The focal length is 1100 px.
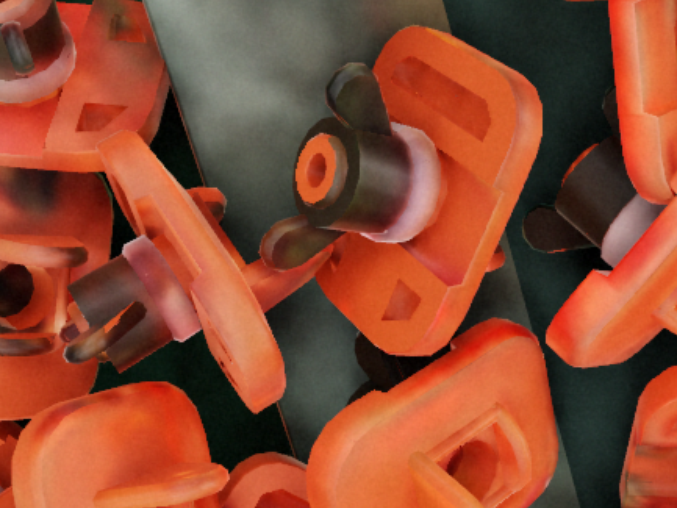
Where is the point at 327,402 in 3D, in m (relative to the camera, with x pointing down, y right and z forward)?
(0.021, -0.002, 0.155)

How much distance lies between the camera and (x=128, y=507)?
0.127 meters

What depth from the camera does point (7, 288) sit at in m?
0.148

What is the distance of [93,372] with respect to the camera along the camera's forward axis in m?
0.154

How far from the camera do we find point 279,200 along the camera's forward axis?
14.6cm

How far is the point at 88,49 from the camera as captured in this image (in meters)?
0.143

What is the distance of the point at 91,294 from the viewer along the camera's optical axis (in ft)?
0.427

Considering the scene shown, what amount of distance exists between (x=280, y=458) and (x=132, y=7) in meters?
0.064

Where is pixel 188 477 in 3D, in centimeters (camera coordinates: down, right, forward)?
(2.5, -1.7, 12.5)

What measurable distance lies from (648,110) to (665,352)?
0.044 meters

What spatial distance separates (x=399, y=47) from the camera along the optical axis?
0.132 meters

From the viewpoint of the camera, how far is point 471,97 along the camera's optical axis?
124 mm

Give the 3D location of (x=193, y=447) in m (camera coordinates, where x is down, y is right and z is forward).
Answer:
(0.025, -0.019, 0.142)

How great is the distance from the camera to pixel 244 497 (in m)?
0.147
